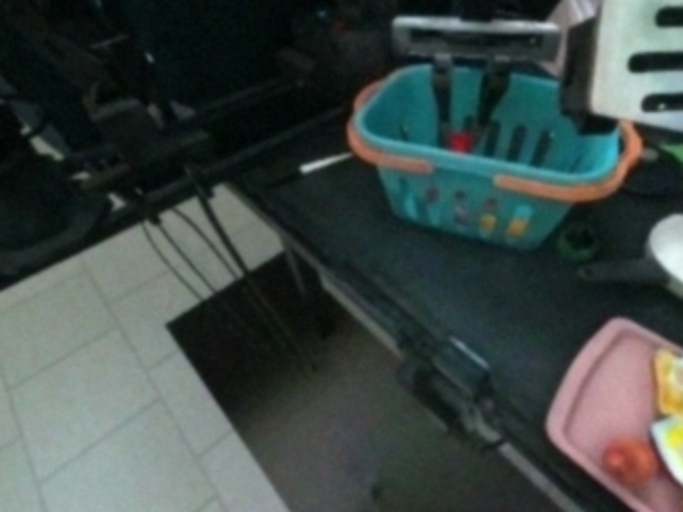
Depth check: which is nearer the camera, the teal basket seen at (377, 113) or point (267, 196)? teal basket seen at (377, 113)
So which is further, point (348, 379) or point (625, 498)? point (348, 379)
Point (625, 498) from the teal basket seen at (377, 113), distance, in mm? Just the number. 403
